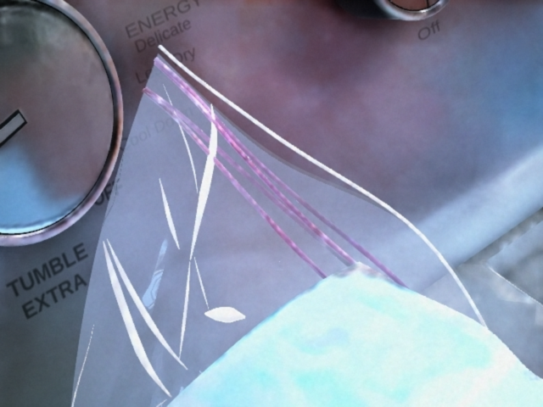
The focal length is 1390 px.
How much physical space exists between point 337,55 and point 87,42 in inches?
4.27

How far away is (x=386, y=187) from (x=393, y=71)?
0.039 metres

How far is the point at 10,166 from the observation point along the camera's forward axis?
35.4 centimetres

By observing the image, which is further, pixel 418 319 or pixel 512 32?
pixel 512 32

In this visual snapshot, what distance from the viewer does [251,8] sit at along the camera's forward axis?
0.427 meters

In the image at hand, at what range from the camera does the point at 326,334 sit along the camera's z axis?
363 millimetres

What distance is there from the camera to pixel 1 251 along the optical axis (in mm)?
382

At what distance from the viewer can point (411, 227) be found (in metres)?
0.391

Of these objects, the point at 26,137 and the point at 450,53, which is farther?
the point at 450,53

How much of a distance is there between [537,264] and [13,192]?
0.228 m

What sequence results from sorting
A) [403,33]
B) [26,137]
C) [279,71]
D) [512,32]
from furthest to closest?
[512,32] > [403,33] > [279,71] > [26,137]

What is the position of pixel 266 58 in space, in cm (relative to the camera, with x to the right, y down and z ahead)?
(-0.1, -4.5, 43.2)

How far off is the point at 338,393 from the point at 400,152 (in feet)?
0.454

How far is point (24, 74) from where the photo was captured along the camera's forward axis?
0.354 m

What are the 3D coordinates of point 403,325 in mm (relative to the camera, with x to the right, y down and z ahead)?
(34, 32, 361)

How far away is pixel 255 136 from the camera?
433 millimetres

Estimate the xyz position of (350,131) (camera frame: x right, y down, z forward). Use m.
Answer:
(0.026, -0.024, 0.457)

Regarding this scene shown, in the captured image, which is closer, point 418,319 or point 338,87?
point 418,319

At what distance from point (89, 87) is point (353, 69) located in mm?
115

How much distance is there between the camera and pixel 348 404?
35.0cm

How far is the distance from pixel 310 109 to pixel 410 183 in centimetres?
5.1

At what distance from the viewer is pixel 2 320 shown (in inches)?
15.10

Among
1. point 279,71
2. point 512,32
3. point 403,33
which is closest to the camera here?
point 279,71
